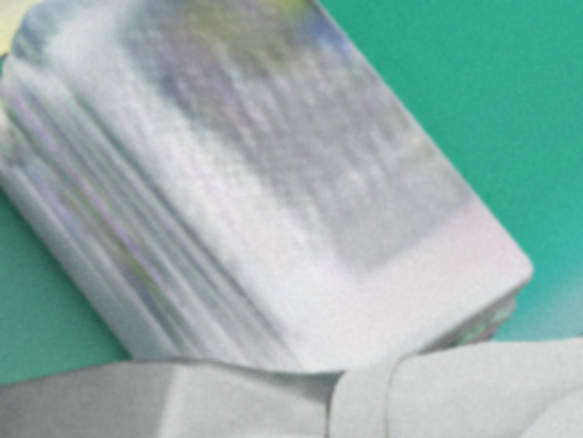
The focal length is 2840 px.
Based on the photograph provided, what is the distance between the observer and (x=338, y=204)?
1.74 m

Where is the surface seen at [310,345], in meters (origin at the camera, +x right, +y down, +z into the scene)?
(0.011, 0.074, 1.675)

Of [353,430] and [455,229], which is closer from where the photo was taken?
[353,430]

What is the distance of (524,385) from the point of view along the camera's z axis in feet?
4.21

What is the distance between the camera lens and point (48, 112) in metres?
1.75

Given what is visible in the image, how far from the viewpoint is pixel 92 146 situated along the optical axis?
172.2 cm

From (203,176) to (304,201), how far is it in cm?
6.5

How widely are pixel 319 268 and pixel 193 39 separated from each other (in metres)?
0.17

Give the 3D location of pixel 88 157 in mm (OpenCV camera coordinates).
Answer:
(-124, -38, 1738)

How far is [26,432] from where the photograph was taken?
1365mm

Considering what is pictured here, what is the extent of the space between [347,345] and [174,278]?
12.0 centimetres

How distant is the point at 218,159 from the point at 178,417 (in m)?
0.41

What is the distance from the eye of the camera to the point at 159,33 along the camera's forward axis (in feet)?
5.75

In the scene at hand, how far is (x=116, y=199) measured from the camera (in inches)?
68.31

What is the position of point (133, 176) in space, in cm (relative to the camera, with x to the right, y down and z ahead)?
(-9.5, -2.6, 170.8)

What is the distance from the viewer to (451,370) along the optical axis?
1304mm

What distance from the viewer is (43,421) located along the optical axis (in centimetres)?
136.5

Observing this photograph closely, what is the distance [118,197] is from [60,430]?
0.39 m

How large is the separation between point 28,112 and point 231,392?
18.53 inches
